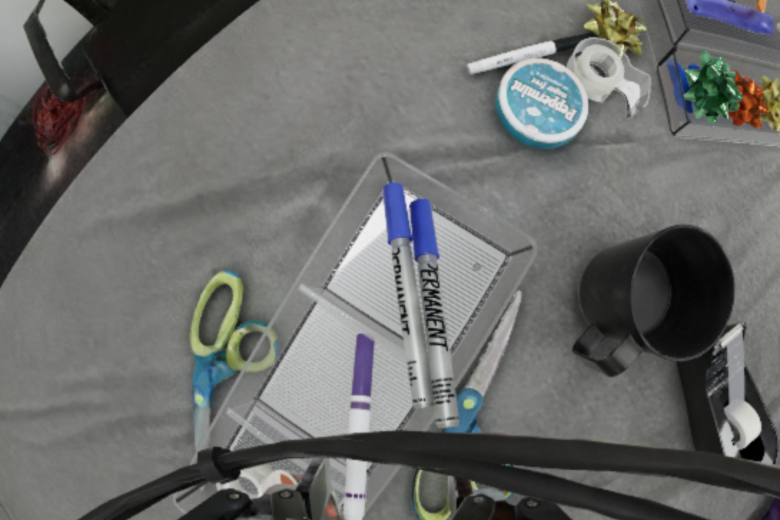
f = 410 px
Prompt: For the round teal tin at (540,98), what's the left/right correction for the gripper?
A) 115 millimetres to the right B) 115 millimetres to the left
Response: A

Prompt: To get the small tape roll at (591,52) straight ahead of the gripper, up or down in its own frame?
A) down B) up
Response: B

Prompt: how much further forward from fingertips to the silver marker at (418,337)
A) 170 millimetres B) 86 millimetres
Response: B

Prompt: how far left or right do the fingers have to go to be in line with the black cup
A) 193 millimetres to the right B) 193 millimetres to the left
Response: A

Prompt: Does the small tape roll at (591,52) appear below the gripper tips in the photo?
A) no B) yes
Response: A

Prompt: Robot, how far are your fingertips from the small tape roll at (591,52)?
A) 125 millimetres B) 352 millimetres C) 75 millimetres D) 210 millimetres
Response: B

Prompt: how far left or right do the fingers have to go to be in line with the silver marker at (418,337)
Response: 14 millimetres to the right

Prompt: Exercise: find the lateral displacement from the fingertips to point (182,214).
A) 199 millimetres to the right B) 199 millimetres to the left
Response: B

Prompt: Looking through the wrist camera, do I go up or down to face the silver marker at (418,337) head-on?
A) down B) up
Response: B

